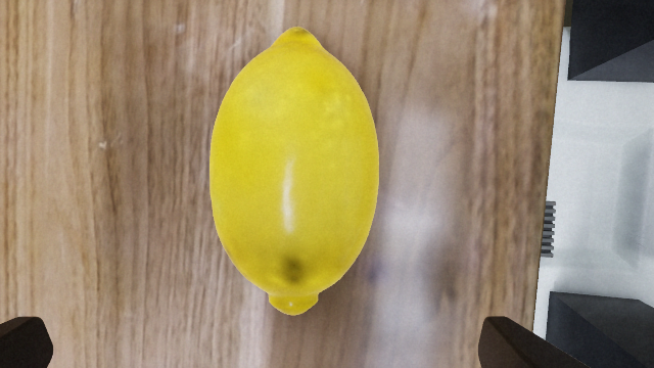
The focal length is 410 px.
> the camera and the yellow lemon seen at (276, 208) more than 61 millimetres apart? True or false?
true
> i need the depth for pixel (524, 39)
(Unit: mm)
Pixel (524, 39) sits about 159 millimetres away.
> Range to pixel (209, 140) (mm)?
That's 179 millimetres.
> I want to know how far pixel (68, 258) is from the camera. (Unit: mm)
It's about 192 millimetres away.
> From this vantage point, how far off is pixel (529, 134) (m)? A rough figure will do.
Maybe 0.16 metres.
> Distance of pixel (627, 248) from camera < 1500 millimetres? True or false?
true
